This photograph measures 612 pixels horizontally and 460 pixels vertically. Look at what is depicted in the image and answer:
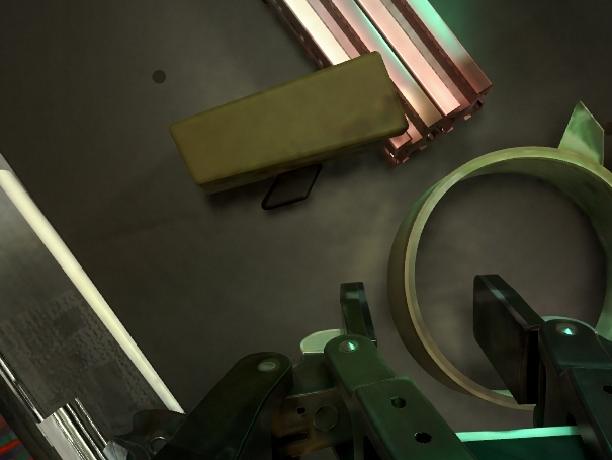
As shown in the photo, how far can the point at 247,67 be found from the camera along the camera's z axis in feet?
0.660

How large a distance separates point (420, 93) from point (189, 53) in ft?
0.283

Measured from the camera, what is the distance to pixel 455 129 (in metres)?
0.200

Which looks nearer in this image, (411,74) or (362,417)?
(362,417)

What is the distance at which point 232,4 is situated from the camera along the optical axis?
0.202 meters

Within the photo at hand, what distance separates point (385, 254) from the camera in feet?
0.648

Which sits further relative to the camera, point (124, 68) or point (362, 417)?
point (124, 68)

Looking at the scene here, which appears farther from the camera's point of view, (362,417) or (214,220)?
(214,220)

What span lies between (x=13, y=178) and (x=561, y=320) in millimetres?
1090

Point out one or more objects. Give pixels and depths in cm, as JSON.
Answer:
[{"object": "tape roll", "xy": [579, 165], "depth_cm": 17.4}]

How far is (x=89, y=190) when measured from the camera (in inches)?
7.84

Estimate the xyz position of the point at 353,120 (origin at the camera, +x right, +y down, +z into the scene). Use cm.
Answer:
(1.5, -3.5, 17.3)

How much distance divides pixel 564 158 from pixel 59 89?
0.587 ft

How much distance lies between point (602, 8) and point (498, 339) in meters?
0.135

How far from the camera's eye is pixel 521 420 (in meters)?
0.195

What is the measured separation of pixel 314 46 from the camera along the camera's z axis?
0.184 metres

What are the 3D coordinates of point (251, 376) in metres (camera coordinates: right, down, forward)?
(-0.011, 0.031, 0.113)

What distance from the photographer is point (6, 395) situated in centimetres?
102.9
